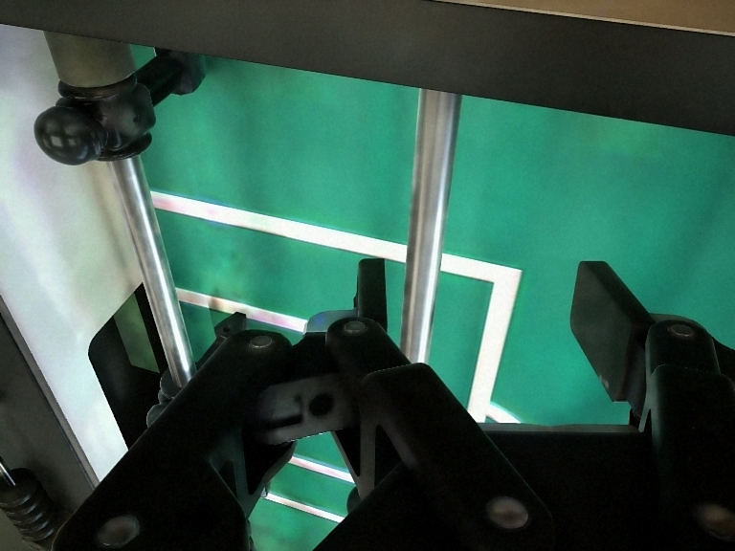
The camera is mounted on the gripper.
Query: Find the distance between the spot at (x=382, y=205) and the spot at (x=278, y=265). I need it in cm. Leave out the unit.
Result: 9.7
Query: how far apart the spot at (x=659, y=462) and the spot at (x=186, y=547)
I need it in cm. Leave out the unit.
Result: 6.5
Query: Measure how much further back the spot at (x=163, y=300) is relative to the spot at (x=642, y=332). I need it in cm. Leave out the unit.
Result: 20.5
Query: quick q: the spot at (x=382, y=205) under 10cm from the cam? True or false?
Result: false
